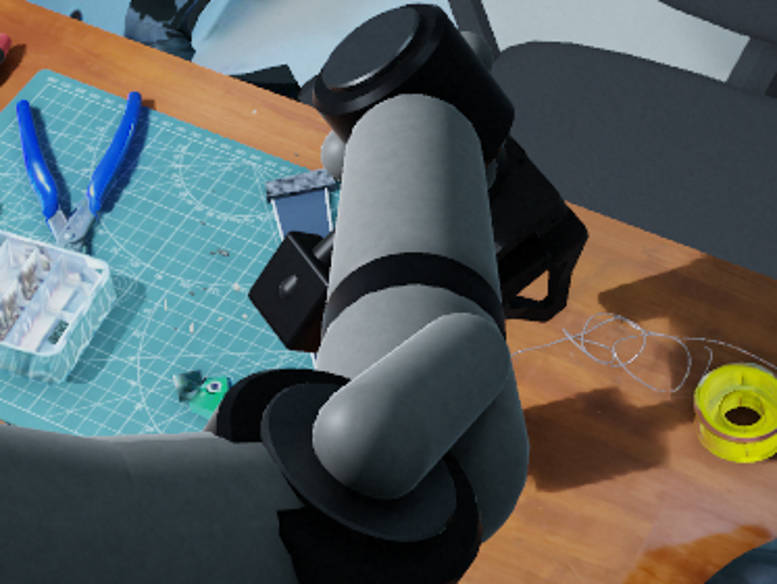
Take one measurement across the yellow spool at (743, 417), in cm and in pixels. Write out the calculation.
True size ≈ 5.2 cm
Opposite edges: (743, 362), (743, 462)
Size in pixels = 462 − 362 = 100 px
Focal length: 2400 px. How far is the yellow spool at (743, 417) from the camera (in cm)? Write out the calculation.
Distance = focal length × true size ÷ size in pixels = 2400 × 5.2 ÷ 100 = 124.8 cm
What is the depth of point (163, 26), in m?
1.598
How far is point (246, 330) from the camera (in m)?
1.262
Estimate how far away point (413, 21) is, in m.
0.937
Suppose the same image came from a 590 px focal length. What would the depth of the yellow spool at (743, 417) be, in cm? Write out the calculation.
Distance = focal length × true size ÷ size in pixels = 590 × 5.2 ÷ 100 = 30.7 cm
